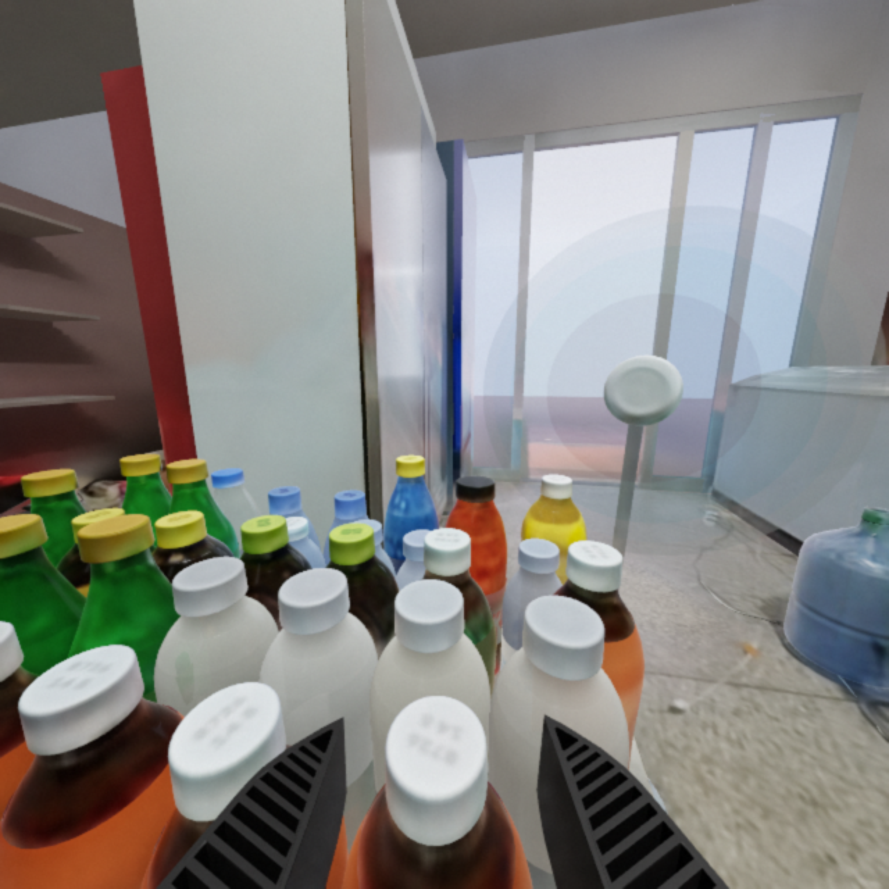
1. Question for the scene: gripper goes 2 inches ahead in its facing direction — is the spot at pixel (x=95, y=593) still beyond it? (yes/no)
yes
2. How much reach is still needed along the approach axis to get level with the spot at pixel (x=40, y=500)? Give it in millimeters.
~196 millimeters
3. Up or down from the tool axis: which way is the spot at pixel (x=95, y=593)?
down
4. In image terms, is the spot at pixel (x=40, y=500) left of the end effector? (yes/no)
yes
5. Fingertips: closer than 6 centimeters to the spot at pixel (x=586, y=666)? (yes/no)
no
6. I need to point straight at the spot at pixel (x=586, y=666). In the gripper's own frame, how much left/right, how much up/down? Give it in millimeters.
55 millimeters to the right, 16 millimeters down
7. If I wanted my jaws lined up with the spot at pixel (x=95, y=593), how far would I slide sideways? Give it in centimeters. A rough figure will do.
19 centimeters to the left
